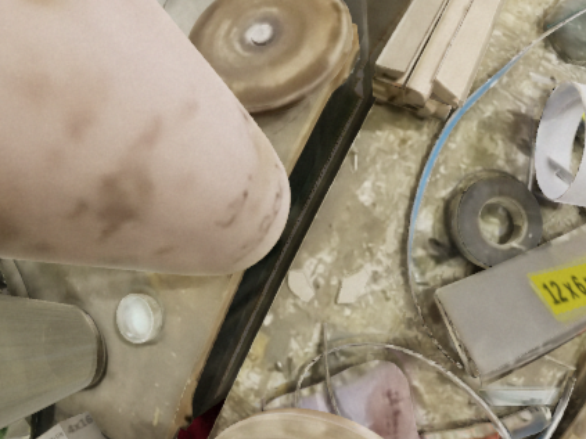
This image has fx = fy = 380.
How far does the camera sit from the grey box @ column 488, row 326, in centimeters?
The depth is 18.3 centimeters.

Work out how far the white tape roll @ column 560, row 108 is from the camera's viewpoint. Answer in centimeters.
I'd estimate 22.4 centimeters.

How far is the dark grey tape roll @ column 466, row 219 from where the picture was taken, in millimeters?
About 234 millimeters.

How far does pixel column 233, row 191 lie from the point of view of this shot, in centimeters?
Maybe 11.7 centimeters.

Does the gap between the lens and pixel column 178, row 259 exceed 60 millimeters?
Yes

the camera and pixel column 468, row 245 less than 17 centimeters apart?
No

